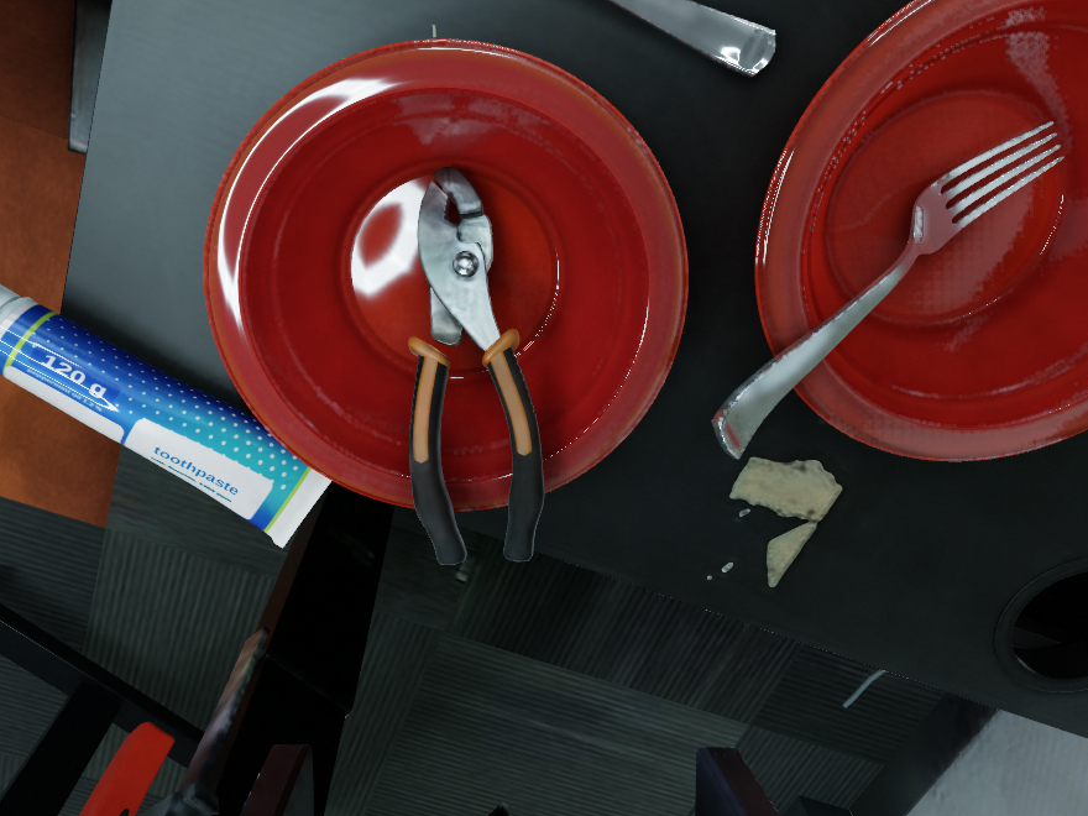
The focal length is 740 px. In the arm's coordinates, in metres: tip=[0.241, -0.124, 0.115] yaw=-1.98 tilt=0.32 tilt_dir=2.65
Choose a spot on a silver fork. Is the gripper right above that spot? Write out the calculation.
Silver fork: pixel (726, 423)
Spot straight below the gripper: (498, 386)
Offset right in the image ≈ 0.077 m
Offset up in the image ≈ 0.015 m (measured in the arm's xy plane; from this camera angle, the point appears below the landing spot)
Image right, in the arm's axes = (cos(yaw), sin(yaw)) = (cos(-1.98), sin(-1.98)) = (-0.398, -0.917)
Image up, in the arm's axes = (-sin(yaw), cos(yaw)) = (0.917, -0.398)
Move = offset right × image right + offset up × image up = 0.077 × (-0.398, -0.917) + 0.015 × (0.917, -0.398) = (-0.017, -0.077) m
Goal = tip + move = (0.241, -0.124) + (-0.017, -0.077) = (0.224, -0.201) m
Distance to move = √((-0.017)² + (-0.077)²) = 0.079 m
Lined up (within 0.02 m)? 0.079 ≥ 0.02, so no
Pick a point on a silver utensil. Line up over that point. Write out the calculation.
Silver utensil: pixel (743, 51)
Spot straight below the gripper: (498, 386)
Offset right in the image ≈ 0.090 m
Offset up in the image ≈ 0.134 m
Image right, in the arm's axes = (cos(yaw), sin(yaw)) = (cos(-1.98), sin(-1.98)) = (-0.398, -0.917)
Image up, in the arm's axes = (-sin(yaw), cos(yaw)) = (0.917, -0.398)
Move = offset right × image right + offset up × image up = 0.090 × (-0.398, -0.917) + 0.134 × (0.917, -0.398) = (0.087, -0.136) m
Goal = tip + move = (0.241, -0.124) + (0.087, -0.136) = (0.328, -0.260) m
Distance to move = √(0.087² + (-0.136)²) = 0.161 m
Lined up to begin with (within 0.02 m)? 0.161 ≥ 0.02, so no
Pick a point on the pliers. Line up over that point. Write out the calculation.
Pliers: pixel (470, 244)
Spot straight below the gripper: (498, 386)
Offset right in the image ≈ -0.012 m
Offset up in the image ≈ 0.065 m
Image right, in the arm's axes = (cos(yaw), sin(yaw)) = (cos(-1.98), sin(-1.98)) = (-0.398, -0.917)
Image up, in the arm's axes = (-sin(yaw), cos(yaw)) = (0.917, -0.398)
Move = offset right × image right + offset up × image up = -0.012 × (-0.398, -0.917) + 0.065 × (0.917, -0.398) = (0.064, -0.015) m
Goal = tip + move = (0.241, -0.124) + (0.064, -0.015) = (0.305, -0.139) m
Distance to move = √(0.064² + (-0.015)²) = 0.066 m
Lined up to begin with (within 0.02 m)? 0.066 ≥ 0.02, so no
